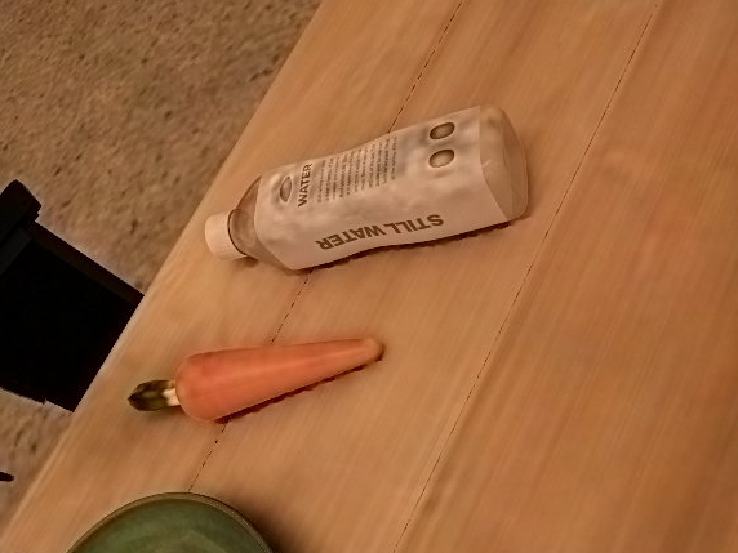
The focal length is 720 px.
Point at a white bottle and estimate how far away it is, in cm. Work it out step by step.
Pixel: (396, 192)
Opposite edges: (231, 234), (524, 154)
Size in the image = sqrt((524 - 231)^2 + (234 - 154)^2) = 304 px
True size ≈ 18.9 cm
Distance from the camera = focal length * true size / size in the image = 720 * 18.9 / 304 = 44.8 cm
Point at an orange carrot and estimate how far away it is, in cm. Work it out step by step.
Pixel: (216, 393)
Opposite edges: (245, 348), (263, 400)
Size in the image = sqrt((263 - 245)^2 + (400 - 348)^2) = 55 px
True size ≈ 3.4 cm
Distance from the camera = focal length * true size / size in the image = 720 * 3.4 / 55 = 44.5 cm
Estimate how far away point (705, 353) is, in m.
0.337
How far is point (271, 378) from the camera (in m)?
0.432
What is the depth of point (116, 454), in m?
0.505
